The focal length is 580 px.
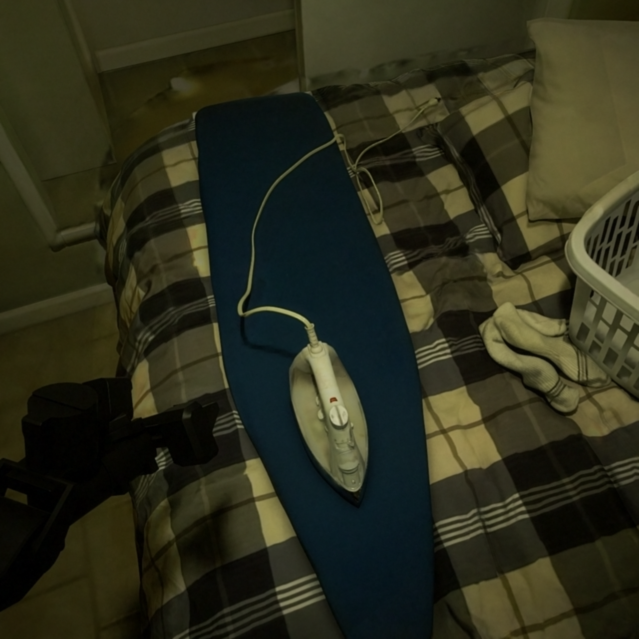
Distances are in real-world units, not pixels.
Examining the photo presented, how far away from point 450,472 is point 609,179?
0.66 metres

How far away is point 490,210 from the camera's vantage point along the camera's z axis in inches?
49.62

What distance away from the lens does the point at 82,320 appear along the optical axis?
206.1 centimetres

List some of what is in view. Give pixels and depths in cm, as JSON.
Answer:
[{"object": "iron power cord", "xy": [313, 340], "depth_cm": 89.7}, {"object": "white sock", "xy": [518, 331], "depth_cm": 108.1}, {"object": "white laundry basket", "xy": [612, 335], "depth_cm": 97.5}]

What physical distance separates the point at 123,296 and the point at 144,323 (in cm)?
19.5

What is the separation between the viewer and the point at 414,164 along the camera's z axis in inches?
55.97

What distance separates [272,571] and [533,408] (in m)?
0.51

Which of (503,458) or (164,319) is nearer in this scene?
(503,458)

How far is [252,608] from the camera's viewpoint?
2.691 feet

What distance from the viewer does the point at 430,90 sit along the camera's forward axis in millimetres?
1559

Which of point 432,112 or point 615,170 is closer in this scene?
point 615,170

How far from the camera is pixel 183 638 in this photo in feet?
2.80

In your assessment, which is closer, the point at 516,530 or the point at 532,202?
the point at 516,530

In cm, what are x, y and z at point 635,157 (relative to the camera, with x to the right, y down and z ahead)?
(60.9, -31.3, 111.2)

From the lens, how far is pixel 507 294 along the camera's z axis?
116.1 cm

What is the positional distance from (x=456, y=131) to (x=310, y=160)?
0.35m

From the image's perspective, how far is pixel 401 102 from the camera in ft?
5.03

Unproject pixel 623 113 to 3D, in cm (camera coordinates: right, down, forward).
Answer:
(59.2, -40.1, 112.4)
